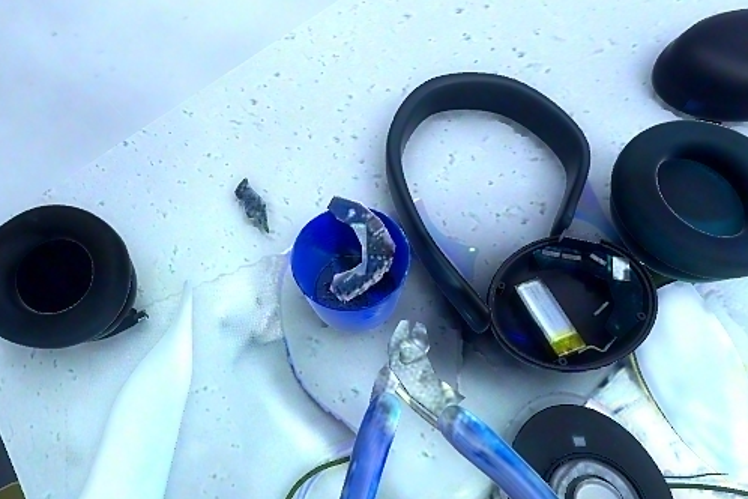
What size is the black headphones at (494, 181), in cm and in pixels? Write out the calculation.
Physical size ≈ 21.6 cm
Endpoints: (444, 75), (583, 372)
Apparent size = √((583 − 444)² + (372 − 75)²) = 328 px
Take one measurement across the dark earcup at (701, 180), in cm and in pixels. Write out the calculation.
Physical size ≈ 9.5 cm
Endpoints: (701, 120), (701, 284)
Apparent size = 284 − 120 = 164 px
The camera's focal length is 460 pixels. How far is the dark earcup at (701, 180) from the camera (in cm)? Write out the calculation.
Distance from the camera = focal length × physical size / apparent size = 460 × 9.5 / 164 = 26.6 cm
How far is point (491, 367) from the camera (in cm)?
26.5
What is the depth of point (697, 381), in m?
0.239
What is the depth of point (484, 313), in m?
0.246
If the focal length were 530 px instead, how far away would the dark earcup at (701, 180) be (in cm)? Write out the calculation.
Distance from the camera = focal length × physical size / apparent size = 530 × 9.5 / 164 = 30.7 cm
